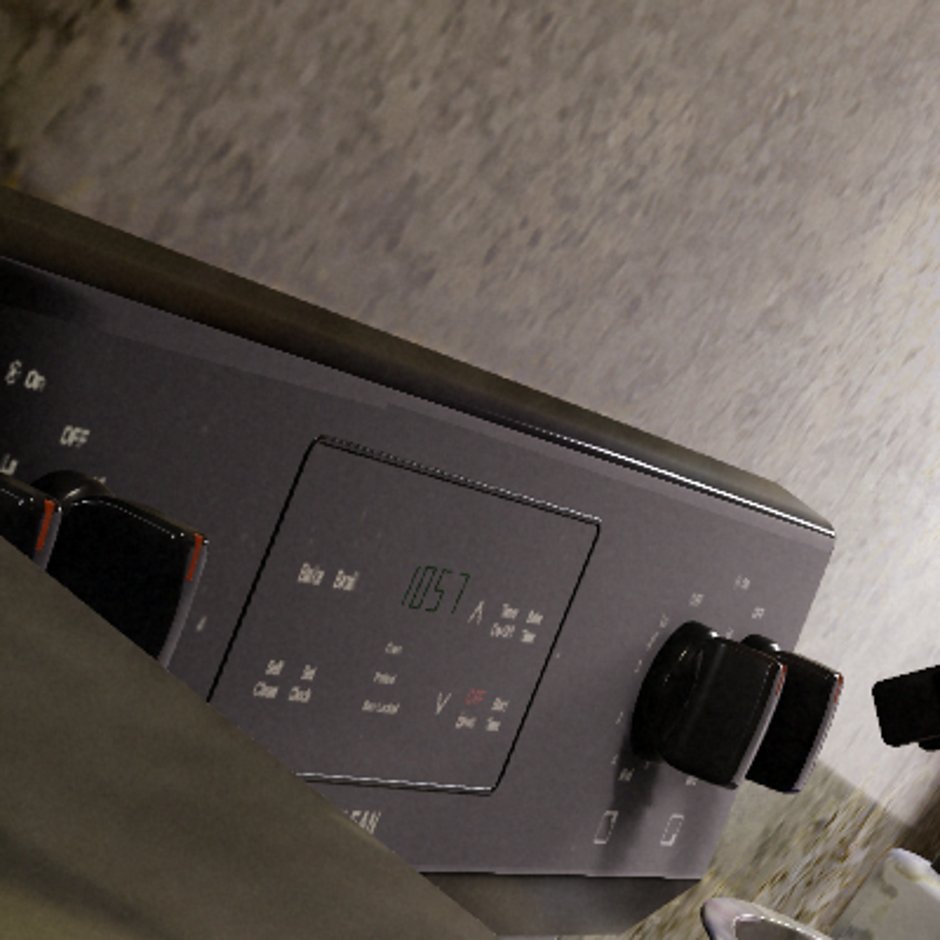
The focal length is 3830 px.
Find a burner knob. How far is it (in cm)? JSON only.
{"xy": [710, 713], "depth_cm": 128.5}
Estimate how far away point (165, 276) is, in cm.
87.7
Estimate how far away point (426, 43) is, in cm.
111.0
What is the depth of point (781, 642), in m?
1.410
